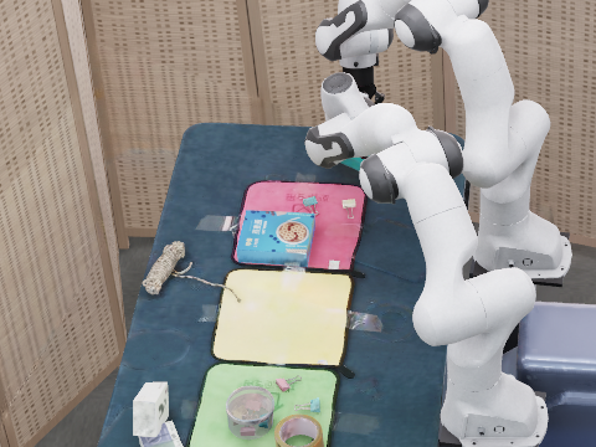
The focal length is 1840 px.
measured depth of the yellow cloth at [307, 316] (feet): 14
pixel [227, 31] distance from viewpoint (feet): 16
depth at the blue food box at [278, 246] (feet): 14
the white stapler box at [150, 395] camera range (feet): 13
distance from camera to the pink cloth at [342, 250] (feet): 14
